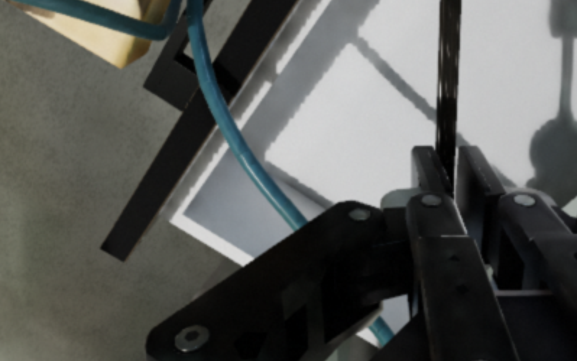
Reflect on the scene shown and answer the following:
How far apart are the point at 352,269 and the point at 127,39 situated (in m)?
0.179

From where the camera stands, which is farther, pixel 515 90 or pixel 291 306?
pixel 515 90

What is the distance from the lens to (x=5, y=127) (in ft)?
4.672

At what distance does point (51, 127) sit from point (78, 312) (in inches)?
26.97

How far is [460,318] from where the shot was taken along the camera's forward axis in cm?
7.9

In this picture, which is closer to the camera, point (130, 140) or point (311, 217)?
point (311, 217)

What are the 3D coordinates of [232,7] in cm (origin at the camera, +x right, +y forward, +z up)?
(-11.9, 108.2, 37.5)

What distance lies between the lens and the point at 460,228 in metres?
0.109

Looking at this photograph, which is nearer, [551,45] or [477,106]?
[551,45]

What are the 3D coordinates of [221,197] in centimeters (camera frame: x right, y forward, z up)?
(-4.7, 39.1, -1.0)

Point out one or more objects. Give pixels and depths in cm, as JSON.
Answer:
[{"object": "bendy blue cable", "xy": [195, 39], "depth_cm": 25.7}]

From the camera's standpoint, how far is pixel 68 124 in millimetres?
1369

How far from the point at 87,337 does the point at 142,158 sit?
79.1 centimetres

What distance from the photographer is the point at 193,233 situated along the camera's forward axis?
14.48 inches

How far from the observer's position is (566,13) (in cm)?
30.6

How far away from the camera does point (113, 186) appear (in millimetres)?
1453

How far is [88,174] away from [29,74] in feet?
0.967

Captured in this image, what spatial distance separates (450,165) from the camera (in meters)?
0.162
